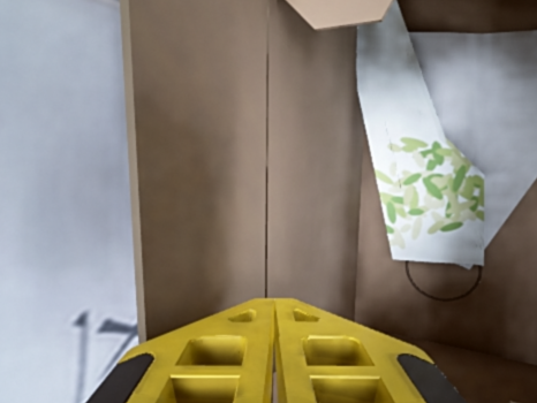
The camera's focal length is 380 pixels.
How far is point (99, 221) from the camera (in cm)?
14.7
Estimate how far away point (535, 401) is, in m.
0.181
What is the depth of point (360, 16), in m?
0.104
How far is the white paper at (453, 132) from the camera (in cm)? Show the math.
Real size ≈ 12.4 cm
Endpoints: (436, 262), (467, 33)
Apparent size = √((467 − 436)² + (262 − 33)²) = 231 px
Depth = focal length × real size ÷ apparent size = 380 × 12.4 ÷ 231 = 20.4 cm
